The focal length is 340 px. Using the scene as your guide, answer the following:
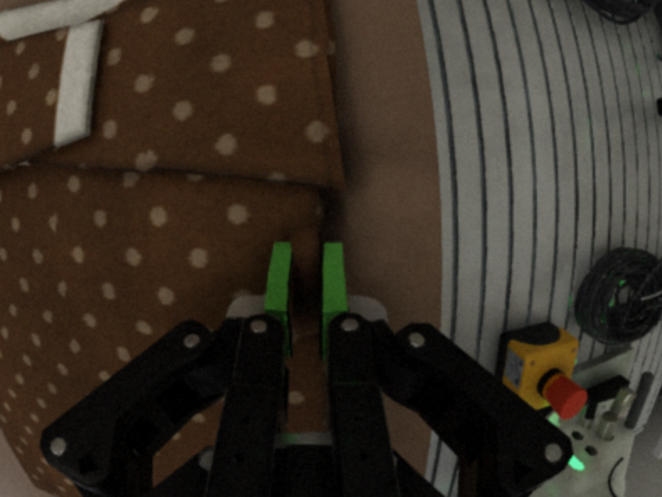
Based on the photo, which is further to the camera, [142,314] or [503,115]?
[503,115]

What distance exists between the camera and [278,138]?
4.87 inches

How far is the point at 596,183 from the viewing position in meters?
0.285

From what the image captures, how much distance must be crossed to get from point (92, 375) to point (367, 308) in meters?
0.164

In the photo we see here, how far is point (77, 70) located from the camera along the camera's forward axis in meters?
0.110

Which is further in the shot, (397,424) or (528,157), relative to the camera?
(528,157)

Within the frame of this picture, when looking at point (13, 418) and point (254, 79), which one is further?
point (13, 418)

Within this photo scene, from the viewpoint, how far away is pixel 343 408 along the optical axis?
6.7cm

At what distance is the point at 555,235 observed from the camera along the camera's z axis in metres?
0.298

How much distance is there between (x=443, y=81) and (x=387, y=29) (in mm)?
163

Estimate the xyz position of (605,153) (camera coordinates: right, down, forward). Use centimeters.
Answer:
(30.9, -9.7, 27.8)

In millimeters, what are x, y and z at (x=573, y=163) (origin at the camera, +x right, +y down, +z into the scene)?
(253, -82, 279)

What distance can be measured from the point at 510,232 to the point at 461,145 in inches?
3.86

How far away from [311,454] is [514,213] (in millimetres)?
294

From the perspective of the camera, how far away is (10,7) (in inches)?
4.16

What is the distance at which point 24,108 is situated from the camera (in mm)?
111

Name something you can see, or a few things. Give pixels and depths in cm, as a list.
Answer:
- emergency stop button (543,372): 26.1 cm

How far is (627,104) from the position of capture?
0.877 ft
